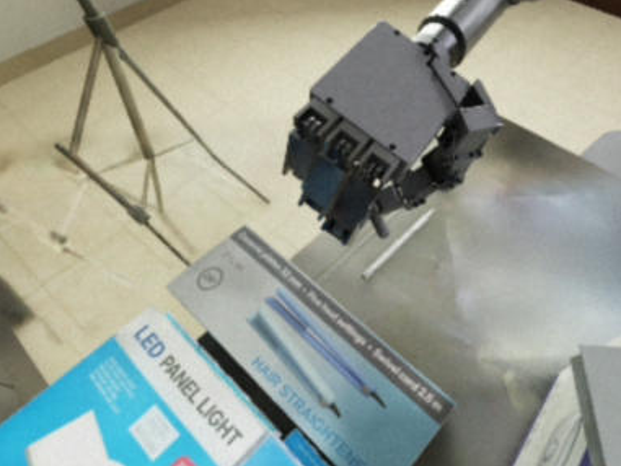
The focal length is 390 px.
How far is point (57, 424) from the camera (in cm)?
32.4
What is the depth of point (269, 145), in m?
1.556
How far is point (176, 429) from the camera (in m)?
0.320
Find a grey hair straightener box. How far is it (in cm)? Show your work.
Pixel: (286, 316)
Edges: (216, 246), (417, 457)
Apparent size = √((417 − 216)² + (457 − 246)²) = 291 px
Actual size ≈ 29.0 cm
Depth = focal length × actual size / apparent size = 390 × 29.0 / 291 = 38.9 cm
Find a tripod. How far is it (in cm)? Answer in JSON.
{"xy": [101, 38], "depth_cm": 78.0}
